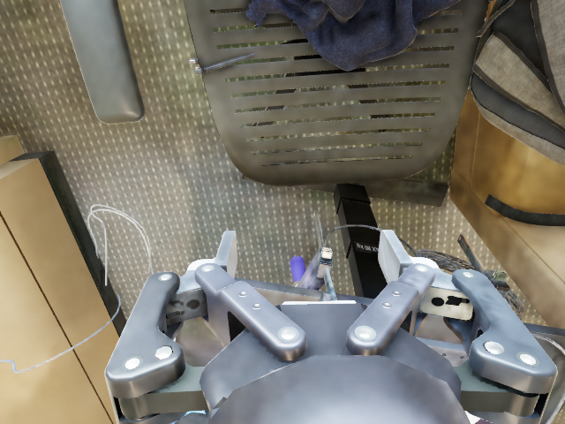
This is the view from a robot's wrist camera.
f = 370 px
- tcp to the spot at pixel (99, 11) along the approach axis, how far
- roughly 22 centimetres
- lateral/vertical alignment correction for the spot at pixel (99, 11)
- 20 centimetres to the left, then 13 centimetres up
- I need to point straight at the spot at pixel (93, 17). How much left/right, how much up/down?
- 20 centimetres to the left, then 13 centimetres up
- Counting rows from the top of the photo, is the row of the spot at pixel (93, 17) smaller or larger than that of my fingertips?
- smaller
